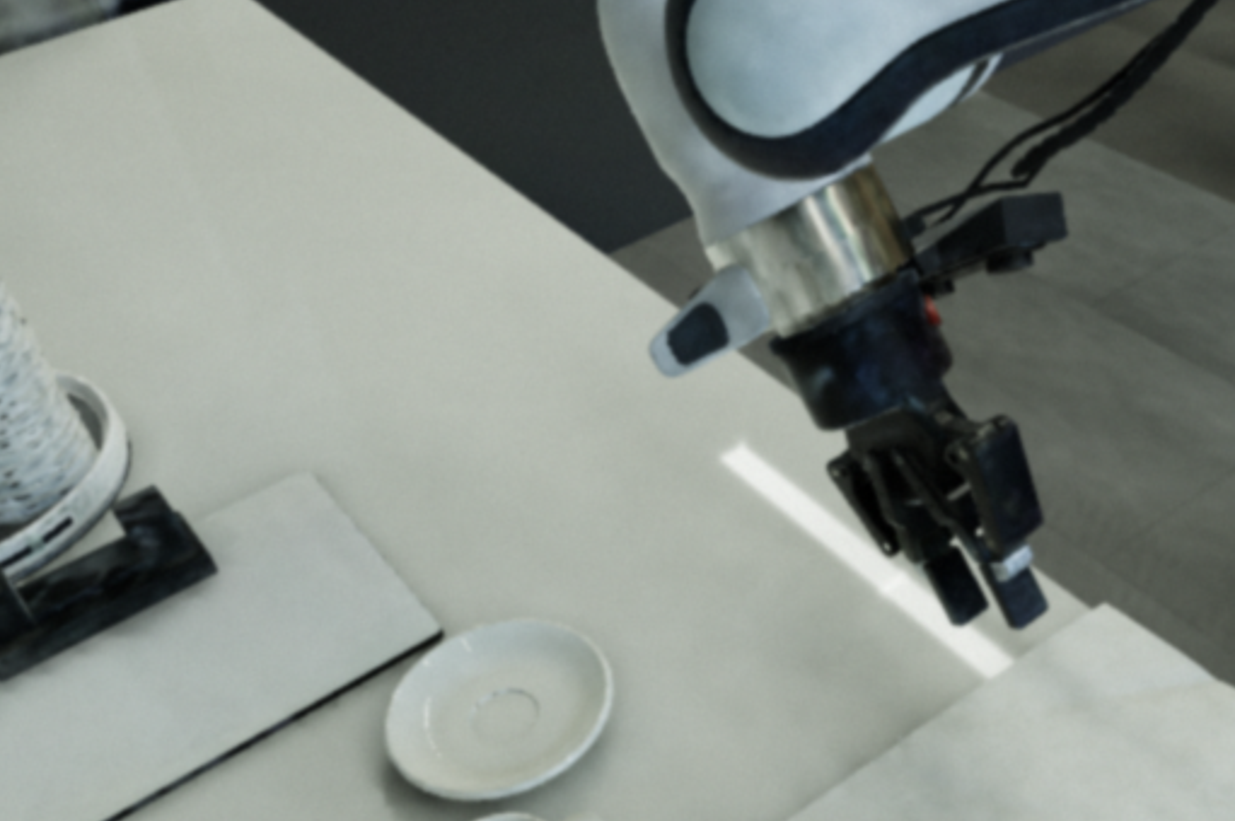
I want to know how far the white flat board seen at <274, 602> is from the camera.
83.4 cm
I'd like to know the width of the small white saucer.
12.2 cm
